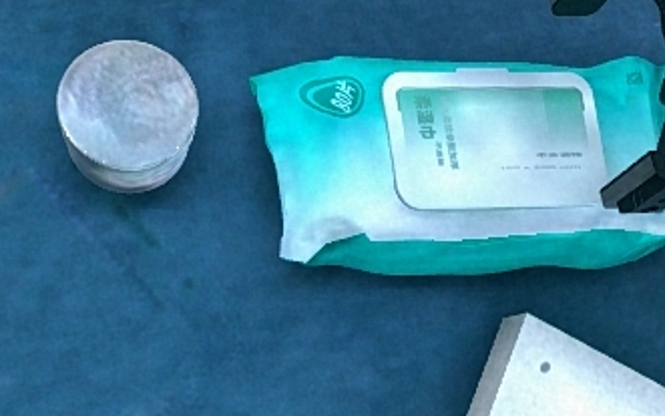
what depth is the spot at <451, 79> at
(in centimeters) No need to be exact. 37 cm.
what depth is the spot at <631, 131> at
(in centimeters) No need to be exact. 39 cm.
what depth is the spot at <545, 55> at
(in centimeters) No need to be exact. 44 cm.
what depth is the spot at <115, 7> at
(in centimeters) No need to be exact. 39 cm.
what depth is the spot at <649, 340> at
(in centimeters) No need to be exact. 41 cm.
what depth is the spot at <366, 165> at
(in centimeters) No need to be exact. 34 cm.
